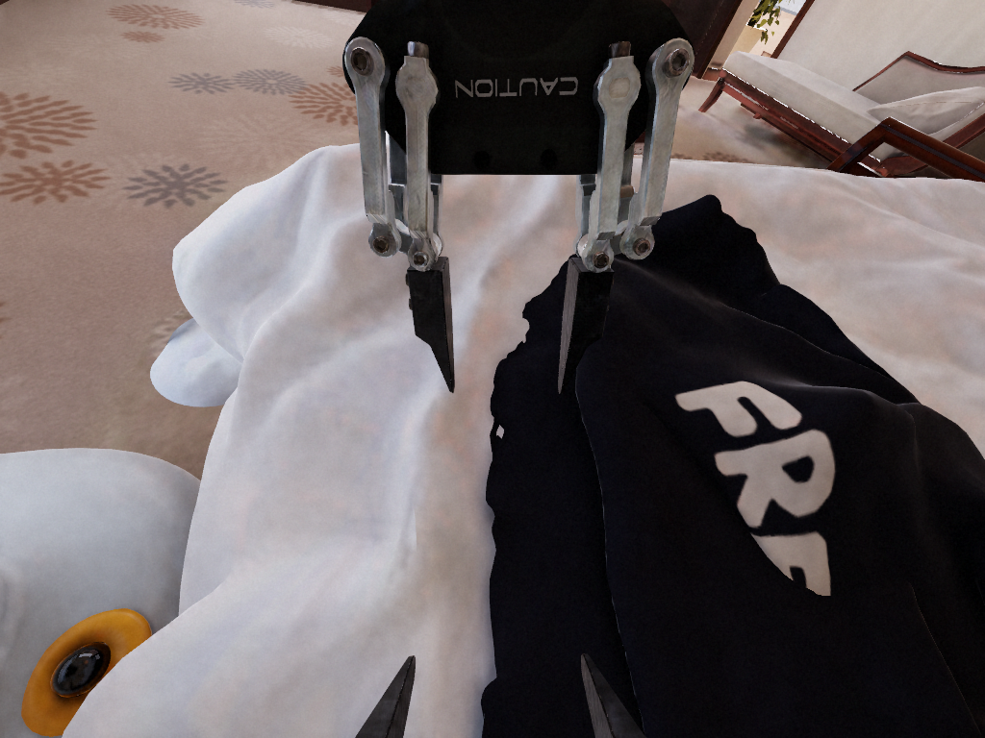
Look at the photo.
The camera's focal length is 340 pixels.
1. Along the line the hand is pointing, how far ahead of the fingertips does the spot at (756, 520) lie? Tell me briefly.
6.7 cm more.
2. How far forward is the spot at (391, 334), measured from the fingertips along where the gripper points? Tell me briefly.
13.2 cm.
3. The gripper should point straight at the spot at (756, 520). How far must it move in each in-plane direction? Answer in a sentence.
Adjust 13.1 cm right and 1.1 cm up.
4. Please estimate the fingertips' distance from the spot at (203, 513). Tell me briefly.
Approximately 21.2 cm.
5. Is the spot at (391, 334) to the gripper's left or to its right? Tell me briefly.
Left, no doubt.
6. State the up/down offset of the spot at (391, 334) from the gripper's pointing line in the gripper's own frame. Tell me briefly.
Looks like 10.8 cm up.
